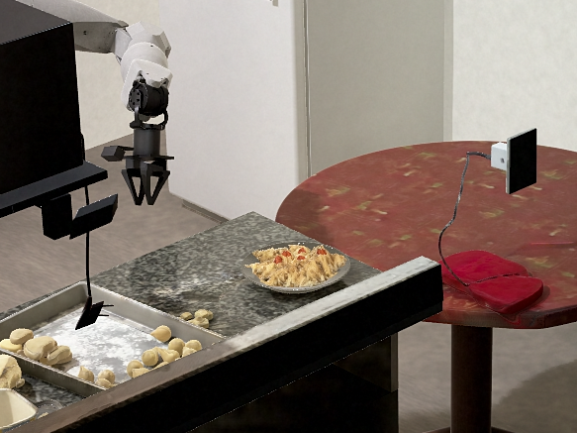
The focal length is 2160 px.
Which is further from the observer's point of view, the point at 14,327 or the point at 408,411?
the point at 408,411

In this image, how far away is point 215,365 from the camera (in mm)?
3816

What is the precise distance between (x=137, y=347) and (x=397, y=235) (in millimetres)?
1124

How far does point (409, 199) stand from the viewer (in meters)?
5.196

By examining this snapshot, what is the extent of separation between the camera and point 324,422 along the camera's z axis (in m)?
4.188

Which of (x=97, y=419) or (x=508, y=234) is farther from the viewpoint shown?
(x=508, y=234)

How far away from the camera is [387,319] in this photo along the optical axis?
13.450ft

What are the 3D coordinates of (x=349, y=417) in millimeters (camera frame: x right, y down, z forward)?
(120, 393, 4221)

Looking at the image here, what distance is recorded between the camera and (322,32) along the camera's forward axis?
20.840 feet

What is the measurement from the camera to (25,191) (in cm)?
345.3

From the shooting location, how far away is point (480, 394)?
17.133 ft

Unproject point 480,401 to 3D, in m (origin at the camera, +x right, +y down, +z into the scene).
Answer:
(0.465, 0.448, 5.230)

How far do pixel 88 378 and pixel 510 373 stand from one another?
7.534ft

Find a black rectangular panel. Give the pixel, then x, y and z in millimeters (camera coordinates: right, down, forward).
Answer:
[524, 178], at (463, -74, 4249)

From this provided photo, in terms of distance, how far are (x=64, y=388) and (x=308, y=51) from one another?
2.591 meters

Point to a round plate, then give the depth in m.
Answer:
(252, 260), 4.312 m

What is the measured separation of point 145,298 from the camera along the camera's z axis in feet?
13.898

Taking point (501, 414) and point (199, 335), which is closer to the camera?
point (199, 335)

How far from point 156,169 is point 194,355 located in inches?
27.88
